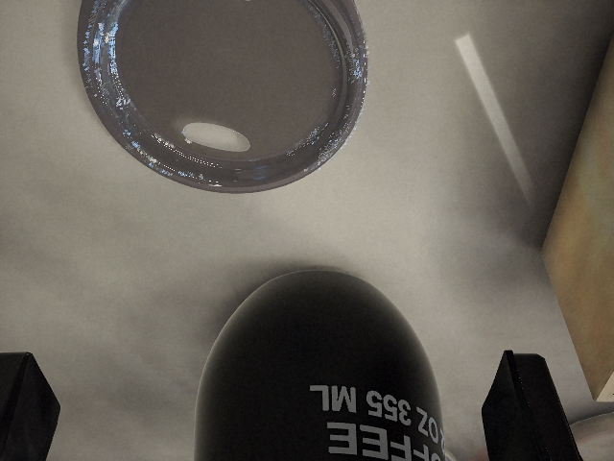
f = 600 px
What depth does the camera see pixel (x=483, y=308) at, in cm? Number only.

25.4

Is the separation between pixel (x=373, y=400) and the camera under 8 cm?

no

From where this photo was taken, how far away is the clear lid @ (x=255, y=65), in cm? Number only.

16.6

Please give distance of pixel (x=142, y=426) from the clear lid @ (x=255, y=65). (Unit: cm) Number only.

23.2

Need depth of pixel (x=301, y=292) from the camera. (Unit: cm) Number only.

21.1

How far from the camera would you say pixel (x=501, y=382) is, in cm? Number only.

11.0

